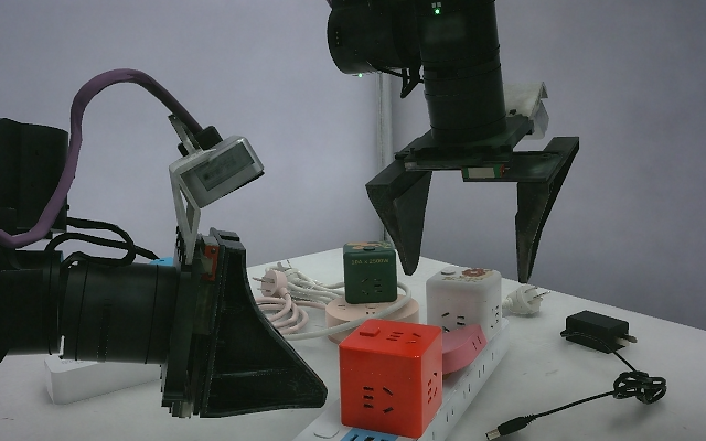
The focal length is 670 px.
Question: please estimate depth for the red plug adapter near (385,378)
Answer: ~45.1 cm.

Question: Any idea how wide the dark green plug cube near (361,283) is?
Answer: ~5.7 cm.

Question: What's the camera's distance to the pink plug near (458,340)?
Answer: ~53.8 cm.

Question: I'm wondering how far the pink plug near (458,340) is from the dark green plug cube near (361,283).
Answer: ~20.6 cm.

